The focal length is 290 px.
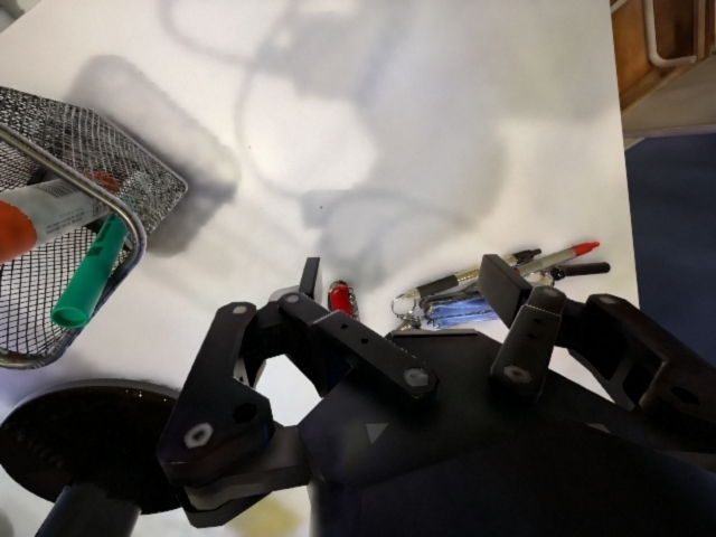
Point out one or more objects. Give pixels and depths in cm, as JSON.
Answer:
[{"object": "green pen", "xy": [91, 281], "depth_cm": 11.1}, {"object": "black mesh pen holder", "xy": [60, 163], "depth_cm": 10.2}, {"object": "red-tipped pen", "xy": [536, 264], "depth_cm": 28.9}]

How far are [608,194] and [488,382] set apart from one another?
0.304 m

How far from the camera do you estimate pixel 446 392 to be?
0.247ft

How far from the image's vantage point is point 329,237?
24.8cm

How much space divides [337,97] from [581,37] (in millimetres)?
186

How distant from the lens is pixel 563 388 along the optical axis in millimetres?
79

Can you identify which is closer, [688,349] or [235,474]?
[235,474]

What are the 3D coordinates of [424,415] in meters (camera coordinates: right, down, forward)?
(0.016, 0.035, 0.070)

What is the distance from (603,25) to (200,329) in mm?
400

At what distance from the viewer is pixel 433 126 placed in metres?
0.224

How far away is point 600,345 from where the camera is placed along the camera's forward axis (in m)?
0.113

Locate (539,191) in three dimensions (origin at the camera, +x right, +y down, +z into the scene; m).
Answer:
(0.164, -0.069, 0.265)

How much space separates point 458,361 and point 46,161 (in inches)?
5.95

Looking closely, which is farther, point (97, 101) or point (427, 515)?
point (97, 101)

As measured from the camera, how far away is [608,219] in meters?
0.292

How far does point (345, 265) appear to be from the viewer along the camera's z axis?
26.2 centimetres

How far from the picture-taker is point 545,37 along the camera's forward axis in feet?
0.694
